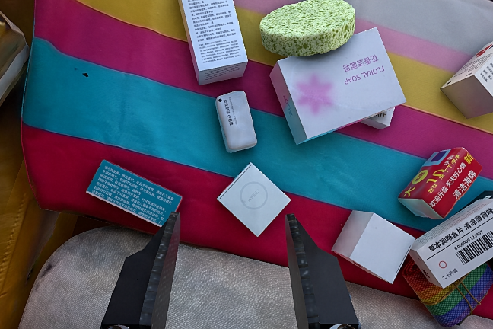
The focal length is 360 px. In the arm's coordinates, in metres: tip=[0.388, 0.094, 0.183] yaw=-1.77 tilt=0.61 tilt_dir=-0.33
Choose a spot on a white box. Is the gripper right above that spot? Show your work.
White box: pixel (475, 244)
Where the gripper would land: (217, 205)
Gap right in the image ≈ 0.191 m
Gap up in the image ≈ -0.028 m
Image right, in the arm's axes = (cos(yaw), sin(yaw)) = (cos(-1.77), sin(-1.77)) = (-0.198, -0.980)
Image up, in the arm's axes = (-sin(yaw), cos(yaw)) = (0.980, -0.198)
Move = gap right × image right + gap up × image up = 0.191 × (-0.198, -0.980) + (-0.028) × (0.980, -0.198) = (-0.065, -0.182) m
Target = tip + move = (0.388, 0.094) + (-0.065, -0.182) = (0.323, -0.088) m
Distance to move = √((-0.065)² + (-0.182)²) = 0.193 m
Lined up (within 0.02 m)? 0.193 ≥ 0.02, so no
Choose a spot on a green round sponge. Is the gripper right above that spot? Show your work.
Green round sponge: pixel (300, 32)
Where the gripper would land: (217, 205)
Gap right in the image ≈ 0.059 m
Gap up in the image ≈ 0.131 m
Image right, in the arm's axes = (cos(yaw), sin(yaw)) = (cos(-1.77), sin(-1.77)) = (-0.198, -0.980)
Image up, in the arm's axes = (-sin(yaw), cos(yaw)) = (0.980, -0.198)
Move = gap right × image right + gap up × image up = 0.059 × (-0.198, -0.980) + 0.131 × (0.980, -0.198) = (0.117, -0.084) m
Target = tip + move = (0.388, 0.094) + (0.117, -0.084) = (0.505, 0.010) m
Distance to move = √(0.117² + (-0.084)²) = 0.144 m
Lined up (within 0.02 m)? 0.144 ≥ 0.02, so no
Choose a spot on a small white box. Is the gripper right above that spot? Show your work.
Small white box: pixel (266, 199)
Where the gripper would land: (217, 205)
Gap right in the image ≈ 0.037 m
Gap up in the image ≈ 0.005 m
Image right, in the arm's axes = (cos(yaw), sin(yaw)) = (cos(-1.77), sin(-1.77)) = (-0.198, -0.980)
Image up, in the arm's axes = (-sin(yaw), cos(yaw)) = (0.980, -0.198)
Move = gap right × image right + gap up × image up = 0.037 × (-0.198, -0.980) + 0.005 × (0.980, -0.198) = (-0.002, -0.037) m
Target = tip + move = (0.388, 0.094) + (-0.002, -0.037) = (0.386, 0.057) m
Distance to move = √((-0.002)² + (-0.037)²) = 0.037 m
Lined up (within 0.02 m)? 0.037 ≥ 0.02, so no
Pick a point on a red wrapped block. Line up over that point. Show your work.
Red wrapped block: pixel (423, 191)
Where the gripper would land: (217, 205)
Gap right in the image ≈ 0.168 m
Gap up in the image ≈ 0.011 m
Image right, in the arm's axes = (cos(yaw), sin(yaw)) = (cos(-1.77), sin(-1.77)) = (-0.198, -0.980)
Image up, in the arm's axes = (-sin(yaw), cos(yaw)) = (0.980, -0.198)
Move = gap right × image right + gap up × image up = 0.168 × (-0.198, -0.980) + 0.011 × (0.980, -0.198) = (-0.022, -0.167) m
Target = tip + move = (0.388, 0.094) + (-0.022, -0.167) = (0.366, -0.073) m
Distance to move = √((-0.022)² + (-0.167)²) = 0.168 m
Lined up before moving (within 0.02 m)? 0.168 ≥ 0.02, so no
